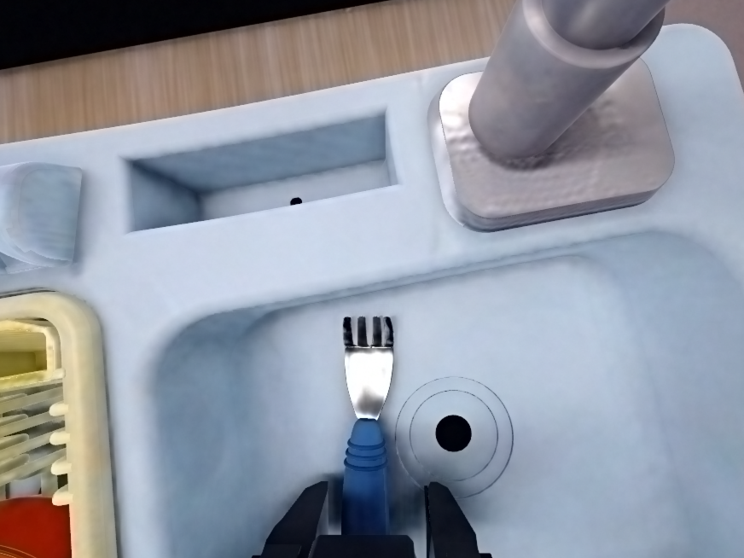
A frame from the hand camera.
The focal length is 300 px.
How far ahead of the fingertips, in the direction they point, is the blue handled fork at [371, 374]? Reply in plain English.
The approach-axis offset between the TCP and the blue handled fork at [371, 374] is 0.6 centimetres.

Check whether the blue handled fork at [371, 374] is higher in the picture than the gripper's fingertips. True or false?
True.

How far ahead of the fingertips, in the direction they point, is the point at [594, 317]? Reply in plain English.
The approach-axis offset between the TCP and the point at [594, 317] is 0.9 centimetres.

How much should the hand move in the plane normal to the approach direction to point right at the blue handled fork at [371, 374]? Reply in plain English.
The in-plane displacement from the gripper axis to the blue handled fork at [371, 374] amounts to 0.3 centimetres left and 6.1 centimetres up.

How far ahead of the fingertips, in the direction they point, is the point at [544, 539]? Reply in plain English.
The approach-axis offset between the TCP and the point at [544, 539] is 0.7 centimetres.

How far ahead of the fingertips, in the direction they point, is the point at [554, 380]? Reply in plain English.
The approach-axis offset between the TCP and the point at [554, 380] is 0.9 centimetres.

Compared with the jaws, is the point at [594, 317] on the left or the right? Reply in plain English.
Measured against the claw, the point at [594, 317] lies right.

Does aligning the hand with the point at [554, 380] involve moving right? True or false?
true

